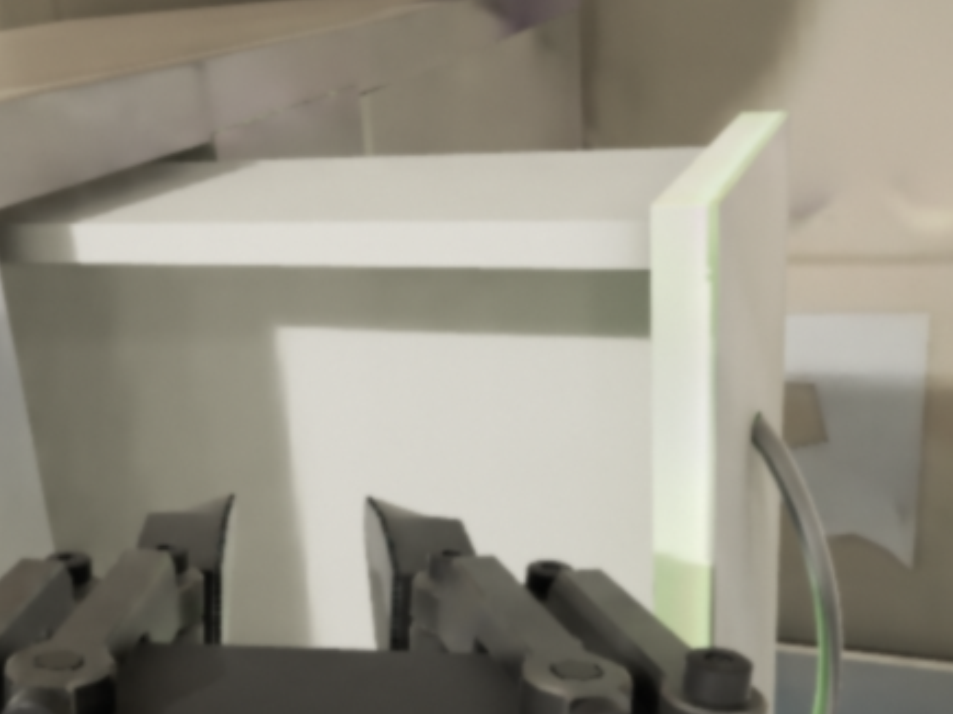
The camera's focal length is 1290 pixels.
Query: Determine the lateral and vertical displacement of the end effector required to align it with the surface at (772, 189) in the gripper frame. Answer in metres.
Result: Right: 0.135 metres, up: 0.051 metres.
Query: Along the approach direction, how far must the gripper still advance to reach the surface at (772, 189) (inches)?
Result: Around 5.6 inches.
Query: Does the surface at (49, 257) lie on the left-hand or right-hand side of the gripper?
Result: Left.
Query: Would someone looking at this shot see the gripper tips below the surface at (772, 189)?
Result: Yes.
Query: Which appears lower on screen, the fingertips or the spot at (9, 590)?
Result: The spot at (9, 590).
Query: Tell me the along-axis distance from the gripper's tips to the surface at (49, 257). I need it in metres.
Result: Around 0.166 metres.
